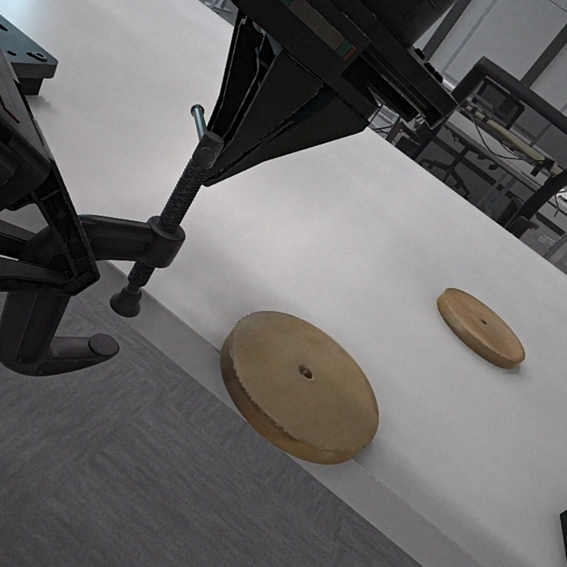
From the viewpoint of this photo, the surface at column 530, row 337 is 54.8 centimetres away.
From the lens, the light wooden disc at column 471, row 318 is about 46.1 centimetres away.
The straight-line distance between the light wooden disc at column 471, row 318 and the surface at column 325, row 565 is 83.5 centimetres.
The surface at column 124, row 439 lies at roughly 104.8 centimetres from the camera.
The surface at column 8, row 427 is at a depth of 93.9 centimetres.
Seen from the camera, of the surface at column 547, row 475 and the surface at column 49, row 312 the further one is the surface at column 547, row 475.
The picture puts the surface at column 325, row 565 at a depth of 108.0 centimetres.
